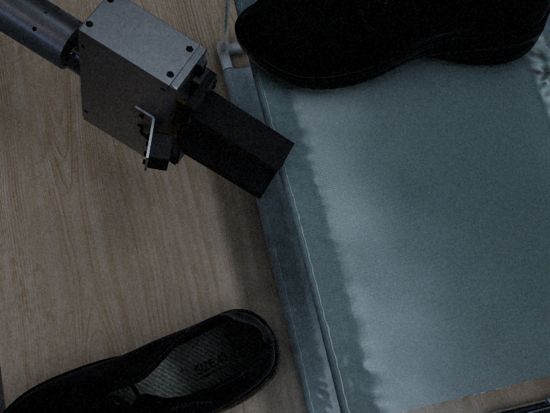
Compute the depth of the spot at pixel (145,361) in camera coordinates.
567mm
Let me know how far beyond the spot at pixel (482,123) the spot at pixel (61,272) sits along the viewing direction.
128mm
Determine whether the spot at pixel (71,147) or the spot at pixel (376,7) is closer to the camera.
the spot at pixel (376,7)
I wonder if the spot at pixel (62,82) is further away from the camera than the spot at pixel (109,49).
yes
how far away is the spot at pixel (109,49) from the spot at pixel (376,7)
204mm
